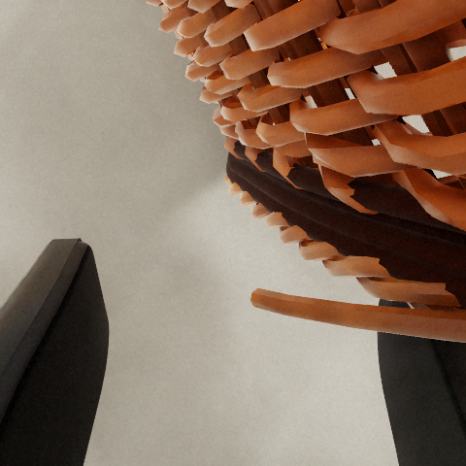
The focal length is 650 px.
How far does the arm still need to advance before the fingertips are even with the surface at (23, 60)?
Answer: 5.0 in or so.
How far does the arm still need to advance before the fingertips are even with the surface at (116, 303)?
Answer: 2.0 in or so.
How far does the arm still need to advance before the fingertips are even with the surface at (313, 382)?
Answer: 0.9 in or so.
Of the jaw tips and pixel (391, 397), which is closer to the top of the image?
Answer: The jaw tips are nearer the top of the image than pixel (391, 397).
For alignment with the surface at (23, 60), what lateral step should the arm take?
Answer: Around 3.0 in left.
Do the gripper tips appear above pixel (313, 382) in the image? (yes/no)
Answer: Yes.
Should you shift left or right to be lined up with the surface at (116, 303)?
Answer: left
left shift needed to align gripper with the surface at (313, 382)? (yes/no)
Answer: no
